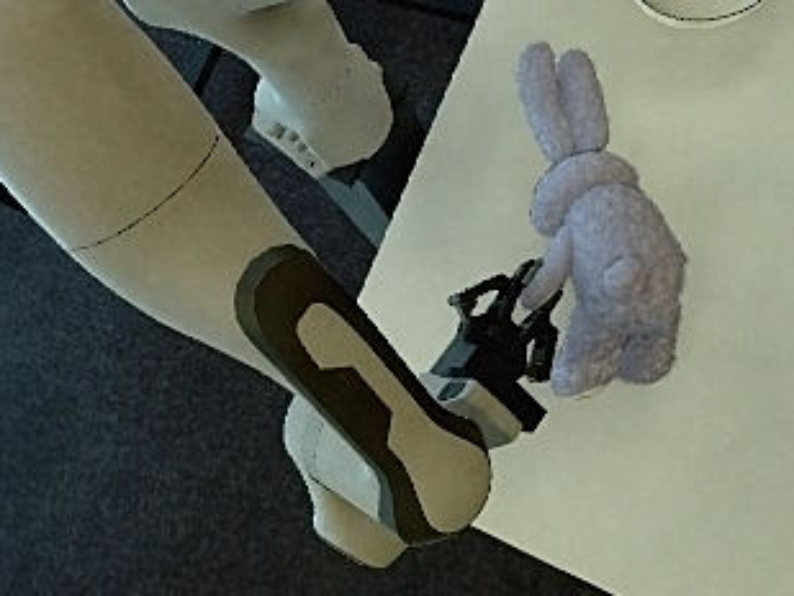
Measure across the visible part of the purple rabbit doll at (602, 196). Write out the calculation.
Actual size ~ 35.1 cm
Edges: (600, 80), (607, 385)
Apparent size = sqrt((607 - 600)**2 + (385 - 80)**2) = 305 px
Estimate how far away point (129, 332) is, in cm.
190.4
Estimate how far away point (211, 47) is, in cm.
179.2
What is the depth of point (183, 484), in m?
1.779
